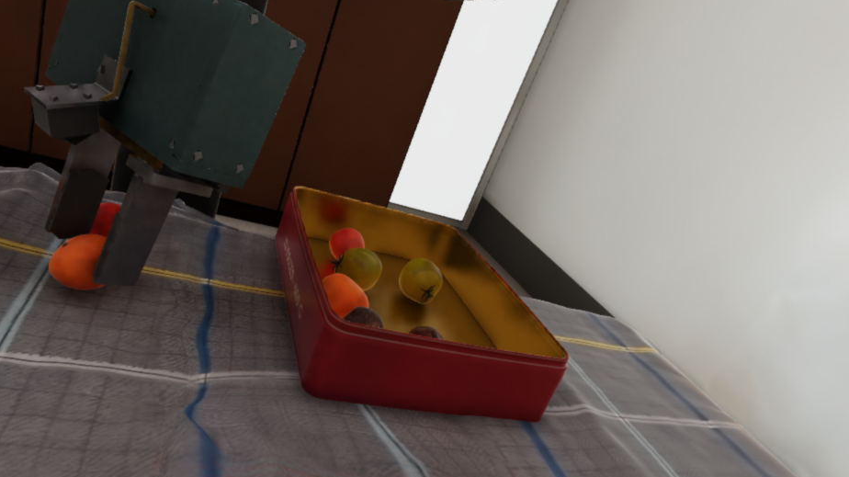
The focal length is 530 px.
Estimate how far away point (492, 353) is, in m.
0.333
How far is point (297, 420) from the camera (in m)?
0.293
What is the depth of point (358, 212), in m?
0.528
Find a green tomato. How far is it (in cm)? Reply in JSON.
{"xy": [416, 273], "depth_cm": 45.6}
